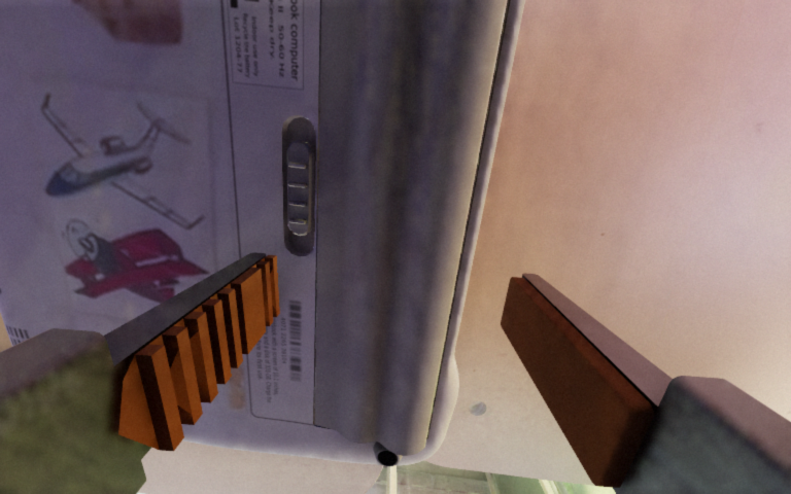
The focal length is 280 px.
the spot at pixel (60, 62) left-right relation to gripper	Left
the spot at pixel (60, 62) z distance from camera	3.4 inches
shift to point the fingers at the grey laptop battery seen at (378, 228)	Left 0.2 inches and up 0.4 inches
the spot at pixel (108, 330) up/down offset (gripper frame)	Down 1.4 inches
fingertip plane to the grey laptop battery seen at (378, 228)	0.8 inches
the spot at pixel (108, 330) left/right of gripper	Left
